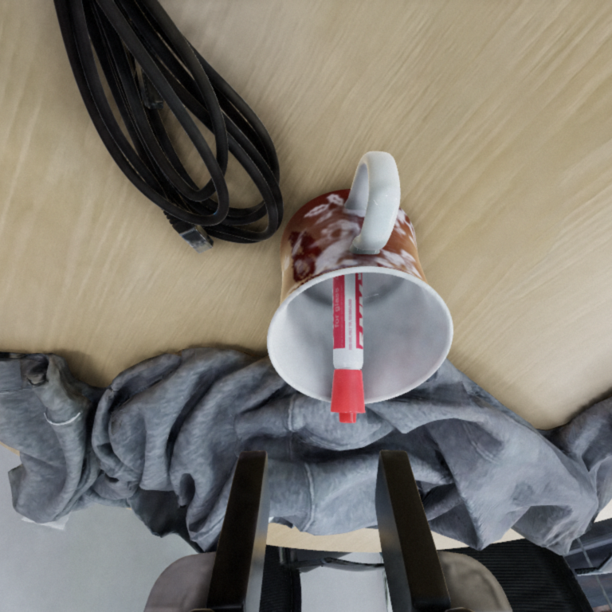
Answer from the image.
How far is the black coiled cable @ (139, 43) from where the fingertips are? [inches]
6.7 inches.
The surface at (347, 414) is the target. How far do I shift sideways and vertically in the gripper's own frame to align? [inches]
Right by 0.6 inches / down by 2.0 inches.
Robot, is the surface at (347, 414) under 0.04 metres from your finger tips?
Nope.
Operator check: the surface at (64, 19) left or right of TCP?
Left.
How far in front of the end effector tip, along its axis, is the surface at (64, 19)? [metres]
0.111 metres.
